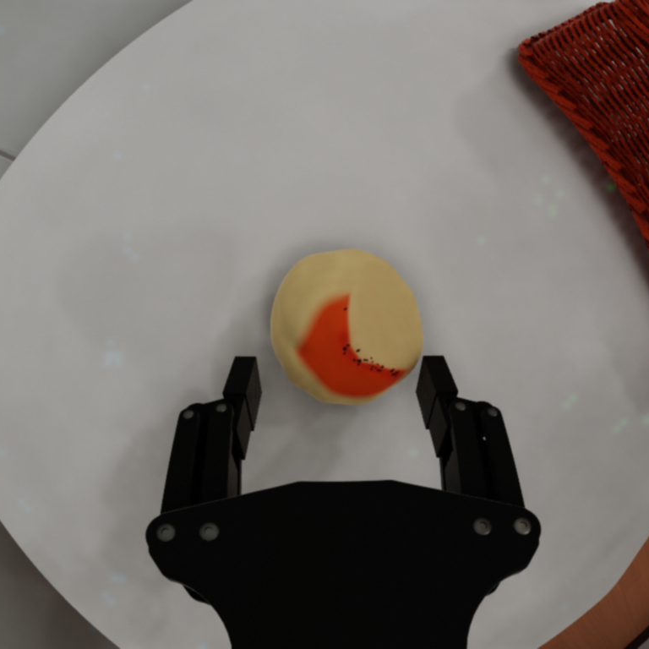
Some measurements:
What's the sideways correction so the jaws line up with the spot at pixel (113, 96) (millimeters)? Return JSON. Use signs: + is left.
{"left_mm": 140}
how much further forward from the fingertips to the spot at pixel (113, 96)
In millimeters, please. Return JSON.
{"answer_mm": 113}
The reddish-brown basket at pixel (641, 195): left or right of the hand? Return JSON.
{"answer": "right"}
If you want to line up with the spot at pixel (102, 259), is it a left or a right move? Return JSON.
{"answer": "left"}
